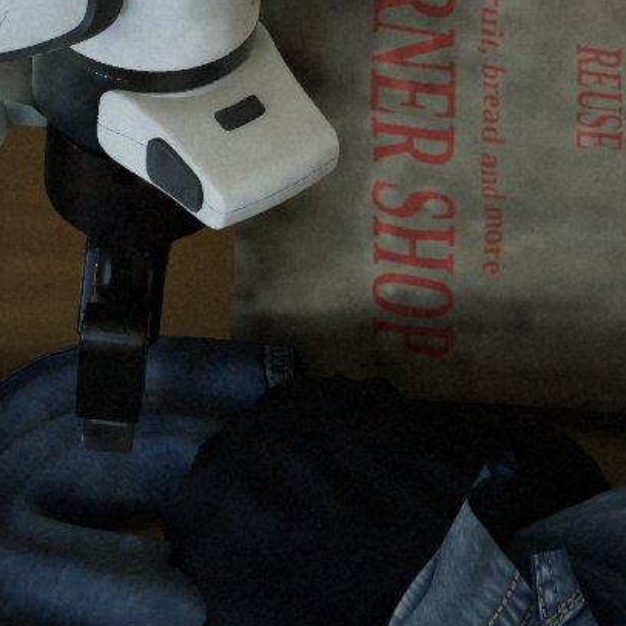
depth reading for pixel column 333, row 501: 122 cm
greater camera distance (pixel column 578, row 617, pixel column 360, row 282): Pixel column 360, row 282
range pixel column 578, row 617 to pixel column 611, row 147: 26 cm
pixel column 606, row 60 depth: 123 cm
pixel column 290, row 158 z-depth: 113 cm
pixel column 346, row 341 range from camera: 136 cm
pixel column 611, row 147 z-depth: 127 cm
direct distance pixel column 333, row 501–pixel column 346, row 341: 16 cm
